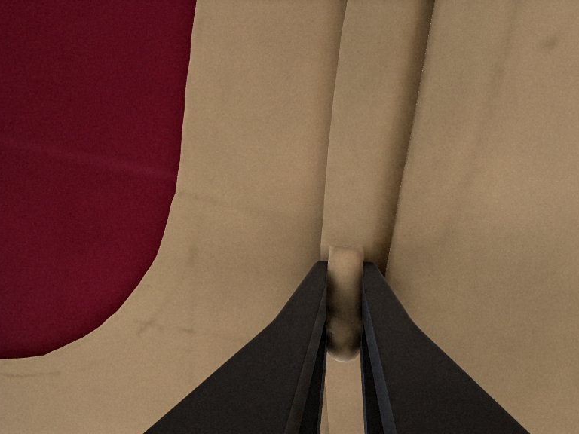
Operator: Figure out whether the spot at pixel x=84, y=65 or the spot at pixel x=363, y=1 is nearer the camera.
Robot: The spot at pixel x=363, y=1 is nearer.
Operator: What depth does the camera see the spot at pixel x=538, y=306 at?
Robot: Estimated at 4.7 inches.
Operator: What depth does the camera see the spot at pixel x=341, y=120 at?
Robot: 3.9 inches or so.
Operator: is the spot at pixel x=176, y=7 further away than 9.6 inches from cam
Robot: no
Operator: Does the spot at pixel x=402, y=208 lie beyond 8 inches of the camera?
Robot: no
Operator: Tell me the distance from the viewpoint to the spot at pixel x=429, y=219.
Robot: 4.1 inches.
